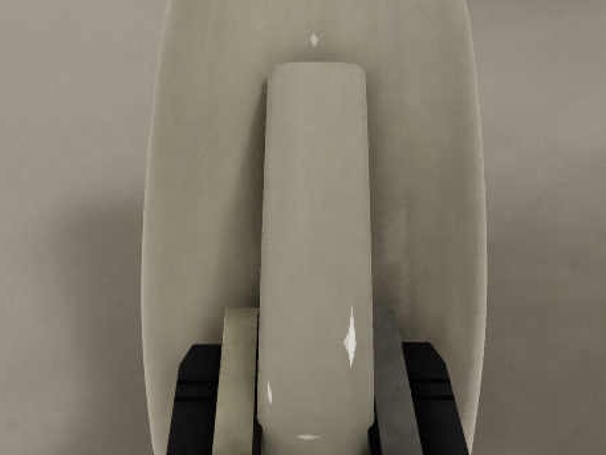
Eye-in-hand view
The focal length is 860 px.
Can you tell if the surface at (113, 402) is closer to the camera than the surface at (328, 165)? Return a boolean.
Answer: false
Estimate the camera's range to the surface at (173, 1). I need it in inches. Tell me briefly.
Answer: Close to 5.5 in.
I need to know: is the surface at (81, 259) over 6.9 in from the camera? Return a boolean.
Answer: true
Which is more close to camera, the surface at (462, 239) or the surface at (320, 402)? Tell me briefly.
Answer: The surface at (320, 402) sits closer.
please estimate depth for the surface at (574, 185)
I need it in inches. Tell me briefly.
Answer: I'd estimate 14.9 in.
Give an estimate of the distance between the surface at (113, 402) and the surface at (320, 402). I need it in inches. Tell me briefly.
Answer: approx 5.9 in
